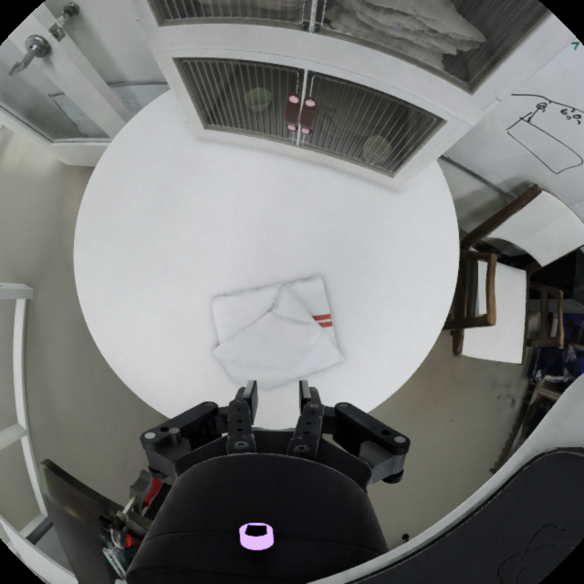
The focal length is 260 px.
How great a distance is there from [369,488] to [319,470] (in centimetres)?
171.2

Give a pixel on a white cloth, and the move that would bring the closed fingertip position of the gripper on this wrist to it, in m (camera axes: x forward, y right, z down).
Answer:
(264, 323), offset (0.287, -0.041, -0.019)

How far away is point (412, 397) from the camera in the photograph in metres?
1.26

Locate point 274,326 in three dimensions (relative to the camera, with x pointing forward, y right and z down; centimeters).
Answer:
(48.7, -3.3, 6.4)

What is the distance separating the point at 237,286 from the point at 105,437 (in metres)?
1.56

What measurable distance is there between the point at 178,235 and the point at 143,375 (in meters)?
0.31

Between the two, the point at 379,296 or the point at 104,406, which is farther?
the point at 104,406

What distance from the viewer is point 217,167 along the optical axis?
19.42 inches

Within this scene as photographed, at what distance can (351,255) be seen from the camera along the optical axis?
19.81 inches

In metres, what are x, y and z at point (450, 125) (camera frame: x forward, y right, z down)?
(0.259, 0.213, -0.224)

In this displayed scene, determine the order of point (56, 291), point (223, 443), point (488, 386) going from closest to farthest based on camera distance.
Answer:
point (223, 443)
point (56, 291)
point (488, 386)

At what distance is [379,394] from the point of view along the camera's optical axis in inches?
19.90

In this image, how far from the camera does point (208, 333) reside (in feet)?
1.62

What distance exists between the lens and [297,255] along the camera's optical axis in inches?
19.66

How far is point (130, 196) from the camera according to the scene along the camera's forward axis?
48.6 cm

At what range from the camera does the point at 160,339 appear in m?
0.49

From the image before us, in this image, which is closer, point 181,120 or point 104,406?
point 181,120

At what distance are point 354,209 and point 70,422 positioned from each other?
6.622ft
